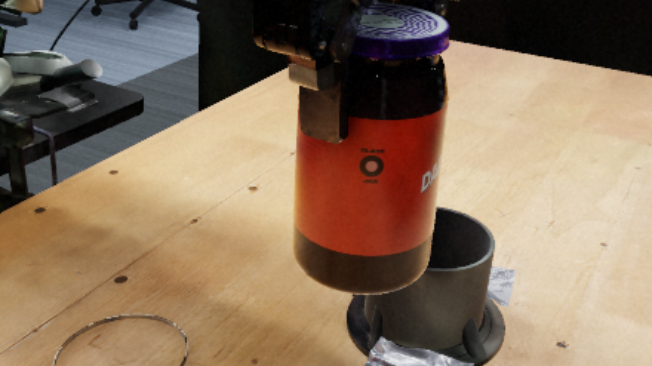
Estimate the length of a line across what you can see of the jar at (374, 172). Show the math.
Physical size: about 7.0 cm
Edge pixels: (294, 169), (440, 176)
Size in the image = sqrt((440 - 294)^2 + (176 - 169)^2) = 146 px
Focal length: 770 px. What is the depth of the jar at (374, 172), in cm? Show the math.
Distance from the camera = focal length * physical size / size in the image = 770 * 7.0 / 146 = 36.9 cm
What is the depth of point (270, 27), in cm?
30.1
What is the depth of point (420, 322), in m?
0.472
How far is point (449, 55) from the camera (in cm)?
105.7
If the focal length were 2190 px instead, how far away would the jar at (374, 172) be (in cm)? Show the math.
Distance from the camera = focal length * physical size / size in the image = 2190 * 7.0 / 146 = 105.0 cm
